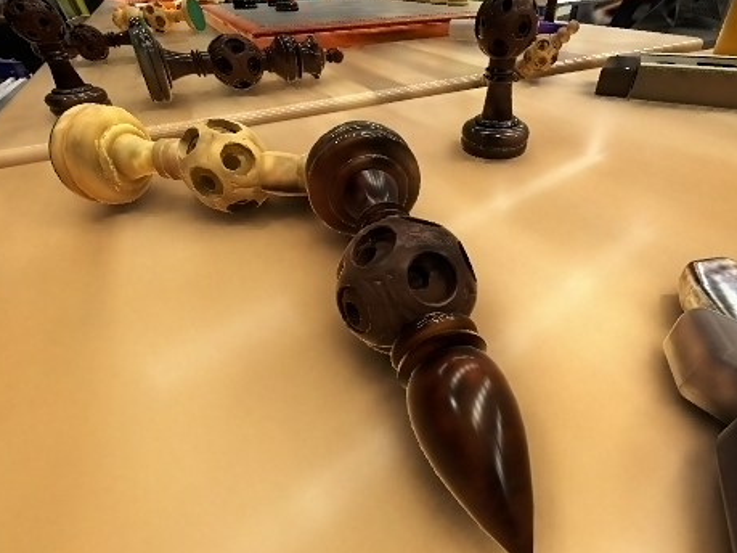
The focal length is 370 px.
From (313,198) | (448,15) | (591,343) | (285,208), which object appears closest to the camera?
(591,343)

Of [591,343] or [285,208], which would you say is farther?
[285,208]

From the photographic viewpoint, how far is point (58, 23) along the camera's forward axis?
20.8 centimetres

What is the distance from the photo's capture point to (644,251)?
0.09 m

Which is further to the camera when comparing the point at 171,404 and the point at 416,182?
the point at 416,182

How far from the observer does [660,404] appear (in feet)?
0.20

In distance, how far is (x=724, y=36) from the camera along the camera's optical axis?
0.24 meters

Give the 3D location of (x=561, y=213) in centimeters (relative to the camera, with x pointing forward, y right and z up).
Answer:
(10.9, 6.4, 2.0)

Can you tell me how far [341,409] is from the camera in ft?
0.22

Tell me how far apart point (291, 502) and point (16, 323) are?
81 mm

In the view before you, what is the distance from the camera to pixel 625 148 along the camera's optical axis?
0.14 meters

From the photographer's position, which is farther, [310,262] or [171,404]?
[310,262]

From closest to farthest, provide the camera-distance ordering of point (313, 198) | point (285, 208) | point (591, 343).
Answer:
point (591, 343), point (313, 198), point (285, 208)

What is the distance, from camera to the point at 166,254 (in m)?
0.11

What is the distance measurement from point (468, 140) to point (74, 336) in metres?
0.14

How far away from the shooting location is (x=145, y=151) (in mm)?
123

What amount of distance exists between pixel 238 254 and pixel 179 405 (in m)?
0.05

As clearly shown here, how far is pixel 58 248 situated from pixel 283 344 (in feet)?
0.27

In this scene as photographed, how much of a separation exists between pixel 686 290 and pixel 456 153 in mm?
103

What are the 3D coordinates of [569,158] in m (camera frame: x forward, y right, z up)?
(0.139, 0.085, 0.048)

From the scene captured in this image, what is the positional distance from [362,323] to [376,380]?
0.047 ft

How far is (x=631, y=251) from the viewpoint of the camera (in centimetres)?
9.2

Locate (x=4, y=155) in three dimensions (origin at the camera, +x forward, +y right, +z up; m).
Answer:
(0.192, -0.160, 0.055)
